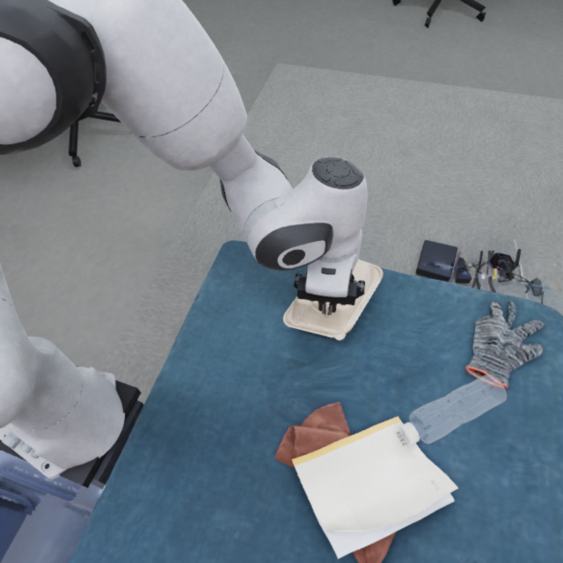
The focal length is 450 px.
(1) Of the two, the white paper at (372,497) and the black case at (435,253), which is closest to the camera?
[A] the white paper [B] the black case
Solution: [A]
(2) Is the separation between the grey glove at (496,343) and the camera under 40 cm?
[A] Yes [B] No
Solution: [B]
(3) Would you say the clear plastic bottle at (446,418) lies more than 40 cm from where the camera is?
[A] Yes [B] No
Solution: [A]
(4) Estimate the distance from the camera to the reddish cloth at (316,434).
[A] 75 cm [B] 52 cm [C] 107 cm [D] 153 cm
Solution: [A]
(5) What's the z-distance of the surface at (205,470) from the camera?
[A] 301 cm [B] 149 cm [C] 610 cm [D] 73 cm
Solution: [D]
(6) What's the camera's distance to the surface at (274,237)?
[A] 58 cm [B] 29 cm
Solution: [A]
